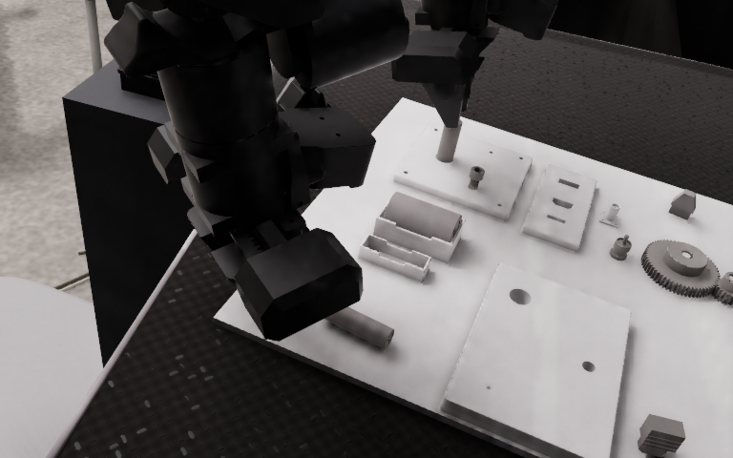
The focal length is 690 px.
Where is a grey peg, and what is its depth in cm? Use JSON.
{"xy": [449, 145], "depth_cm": 65.0}
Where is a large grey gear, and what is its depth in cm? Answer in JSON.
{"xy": [671, 260], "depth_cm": 57.7}
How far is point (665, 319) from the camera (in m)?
0.55
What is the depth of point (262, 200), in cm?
39.2
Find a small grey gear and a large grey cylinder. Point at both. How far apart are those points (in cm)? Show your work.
Small grey gear: pixel (722, 285), depth ≈ 56.9 cm
Large grey cylinder: pixel (439, 218), depth ≈ 55.3 cm
Gap in the image plane ≈ 24.0 cm
Depth gap = 56.9 - 55.3 = 1.6 cm
Distance = √(gap in the image plane² + depth gap²) = √(24.0² + 1.6²) = 24.1 cm
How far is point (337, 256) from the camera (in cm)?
37.4
